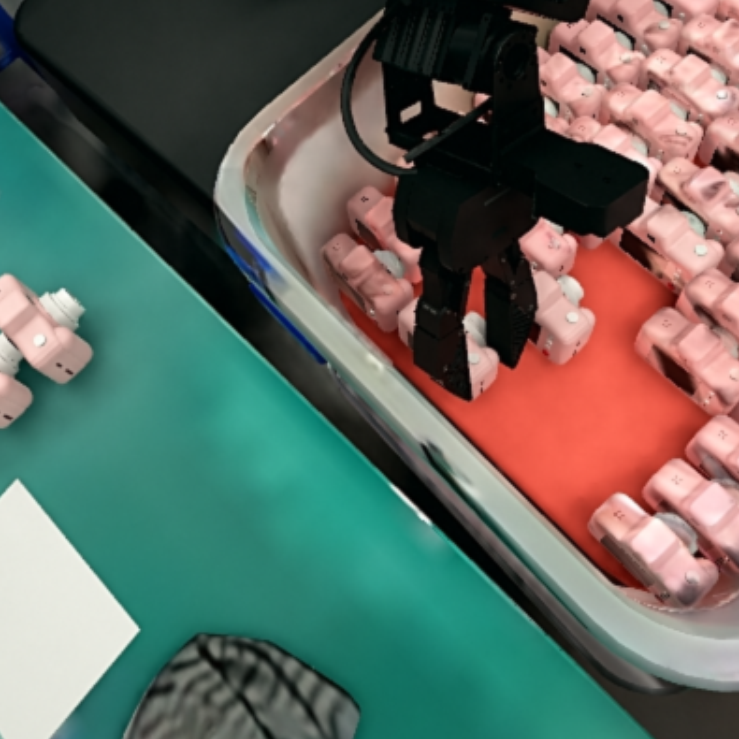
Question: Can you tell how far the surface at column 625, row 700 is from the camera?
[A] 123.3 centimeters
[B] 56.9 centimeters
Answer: A

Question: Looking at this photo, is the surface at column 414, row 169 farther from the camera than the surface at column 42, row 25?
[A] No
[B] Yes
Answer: A

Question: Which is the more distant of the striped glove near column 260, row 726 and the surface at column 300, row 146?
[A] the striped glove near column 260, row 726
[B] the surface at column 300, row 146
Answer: B

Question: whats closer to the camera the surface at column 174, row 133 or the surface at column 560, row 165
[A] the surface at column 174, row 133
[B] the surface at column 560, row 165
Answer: B

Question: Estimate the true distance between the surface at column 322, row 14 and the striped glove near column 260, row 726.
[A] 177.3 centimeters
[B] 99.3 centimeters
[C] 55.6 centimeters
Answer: B

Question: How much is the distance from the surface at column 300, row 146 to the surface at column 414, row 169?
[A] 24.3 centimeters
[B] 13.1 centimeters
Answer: B

